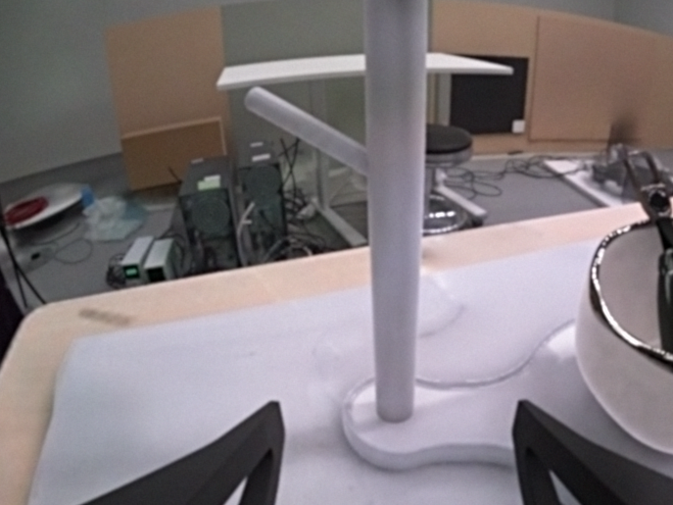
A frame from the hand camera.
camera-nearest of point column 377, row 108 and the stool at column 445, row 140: Point column 377, row 108.
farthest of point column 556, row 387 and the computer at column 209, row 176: The computer at column 209, row 176.
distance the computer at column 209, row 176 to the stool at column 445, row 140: 814 millimetres.
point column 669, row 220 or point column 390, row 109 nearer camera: Point column 390, row 109.
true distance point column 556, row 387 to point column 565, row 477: 147 millimetres.
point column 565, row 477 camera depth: 75 millimetres.
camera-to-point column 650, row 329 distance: 206 millimetres.
